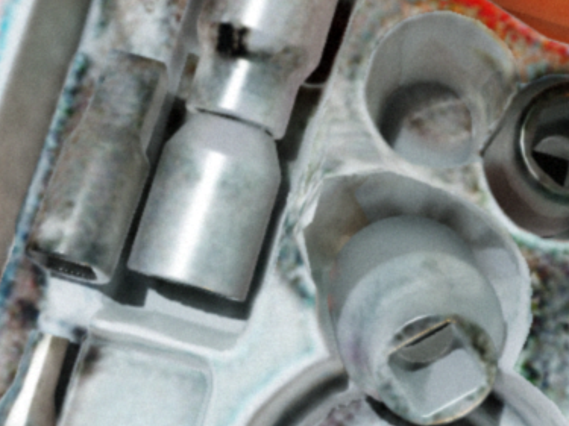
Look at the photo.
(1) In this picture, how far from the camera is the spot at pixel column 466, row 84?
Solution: About 13.3 centimetres.
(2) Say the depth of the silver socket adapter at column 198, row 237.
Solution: About 11.8 centimetres.
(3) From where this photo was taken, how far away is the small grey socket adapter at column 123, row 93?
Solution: About 12.2 centimetres.
